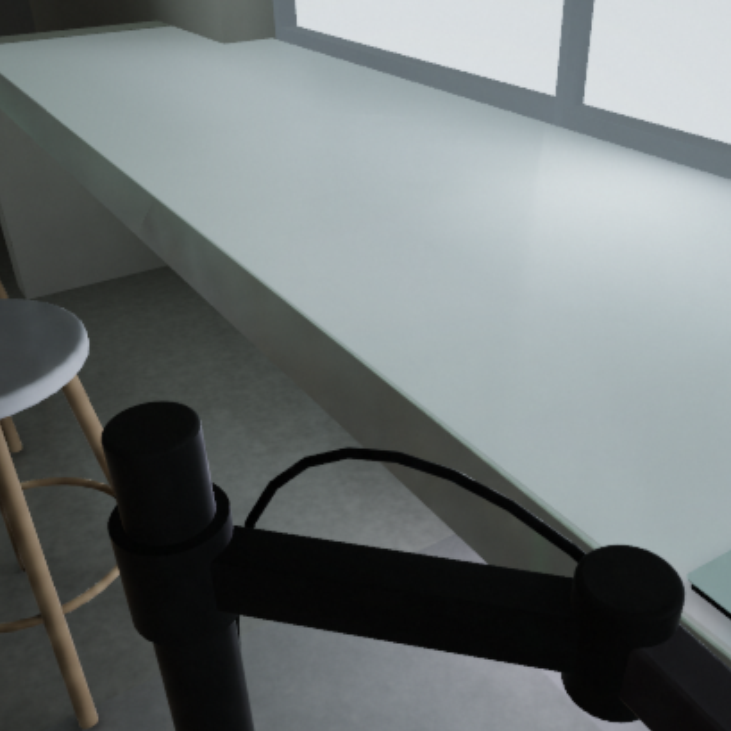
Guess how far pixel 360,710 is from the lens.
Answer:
Maybe 144.5 cm.
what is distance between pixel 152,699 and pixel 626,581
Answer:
My estimate is 141.8 cm.
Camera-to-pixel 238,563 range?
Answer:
Somewhere near 28.4 cm.
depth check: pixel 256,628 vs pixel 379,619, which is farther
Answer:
My answer is pixel 256,628.
